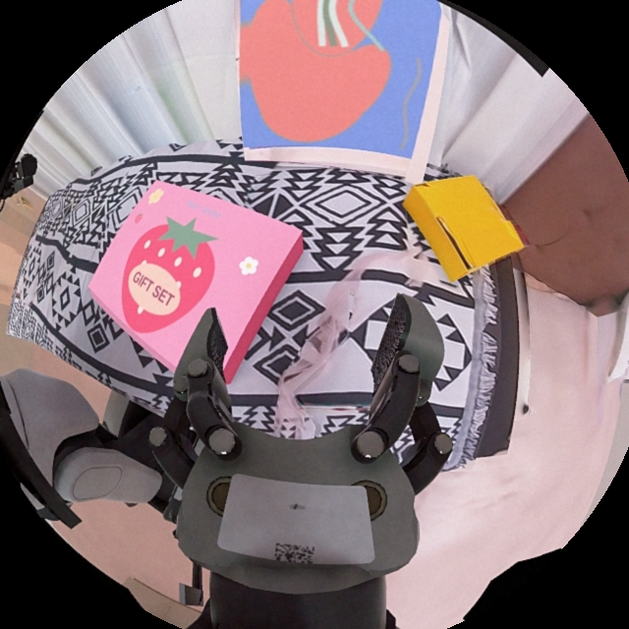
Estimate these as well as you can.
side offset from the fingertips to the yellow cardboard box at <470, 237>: 26 centimetres to the right
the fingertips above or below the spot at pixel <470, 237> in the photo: Below
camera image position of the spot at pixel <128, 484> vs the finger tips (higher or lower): Lower
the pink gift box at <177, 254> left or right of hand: Left
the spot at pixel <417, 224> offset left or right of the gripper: 19 centimetres to the right
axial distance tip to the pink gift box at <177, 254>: 17 centimetres
